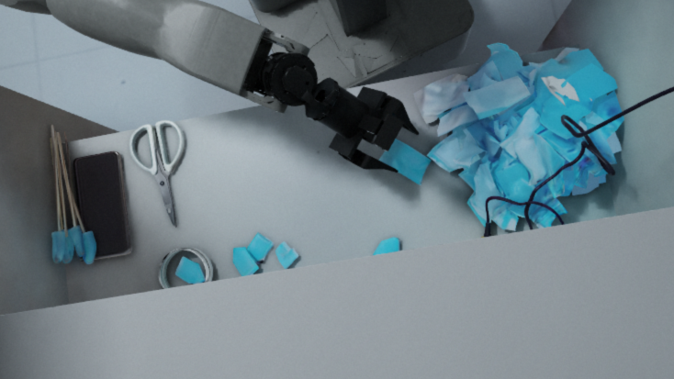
From the pale blue offcut seen at (x=450, y=88) to the black phone seen at (x=106, y=168) it is 582 mm.
In camera coordinates, the pale blue offcut seen at (x=450, y=88) has a depth of 886 mm.
The real-world distance between the blue-tipped wooden stick seen at (x=58, y=252) and the scissors seen at (x=163, y=175) is approximately 206 mm.
From the lens, point (x=567, y=328) is about 498 mm away.
